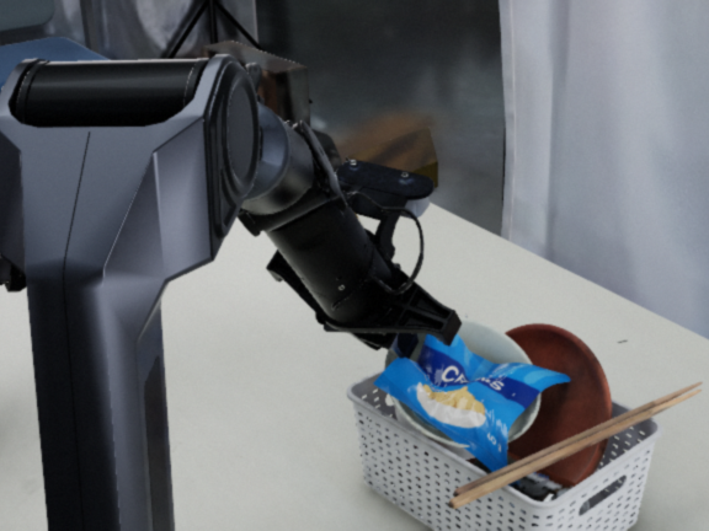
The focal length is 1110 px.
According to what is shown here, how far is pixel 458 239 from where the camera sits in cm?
138.4

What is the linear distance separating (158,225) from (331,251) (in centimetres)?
32.4

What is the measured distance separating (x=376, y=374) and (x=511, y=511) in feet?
0.567

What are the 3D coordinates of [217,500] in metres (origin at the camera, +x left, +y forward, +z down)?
(0.115, 0.927, 0.197)

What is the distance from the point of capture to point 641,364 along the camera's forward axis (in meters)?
1.102

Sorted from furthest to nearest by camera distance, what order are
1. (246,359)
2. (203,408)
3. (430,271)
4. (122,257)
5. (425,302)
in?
(430,271) → (246,359) → (203,408) → (425,302) → (122,257)

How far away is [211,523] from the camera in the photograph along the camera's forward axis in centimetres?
90.1

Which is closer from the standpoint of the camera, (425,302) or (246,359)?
(425,302)

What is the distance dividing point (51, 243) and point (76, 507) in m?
0.101

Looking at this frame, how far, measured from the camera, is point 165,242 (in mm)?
421

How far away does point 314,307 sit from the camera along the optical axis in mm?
825

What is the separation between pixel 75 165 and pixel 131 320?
0.062 m

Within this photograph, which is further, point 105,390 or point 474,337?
point 474,337

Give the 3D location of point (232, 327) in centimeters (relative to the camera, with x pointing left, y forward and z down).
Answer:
(13.2, 119.7, 6.7)

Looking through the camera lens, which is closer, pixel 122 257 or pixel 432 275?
pixel 122 257

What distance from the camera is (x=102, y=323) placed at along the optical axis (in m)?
0.401

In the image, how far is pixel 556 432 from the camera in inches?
35.12

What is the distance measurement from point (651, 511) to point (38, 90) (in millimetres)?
642

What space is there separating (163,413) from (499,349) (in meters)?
0.512

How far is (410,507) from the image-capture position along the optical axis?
35.25 inches

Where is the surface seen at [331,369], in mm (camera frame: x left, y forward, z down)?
(23, 1112, 104)

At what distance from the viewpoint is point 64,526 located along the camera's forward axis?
0.423m

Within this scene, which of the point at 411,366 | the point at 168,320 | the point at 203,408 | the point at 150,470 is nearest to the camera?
the point at 150,470
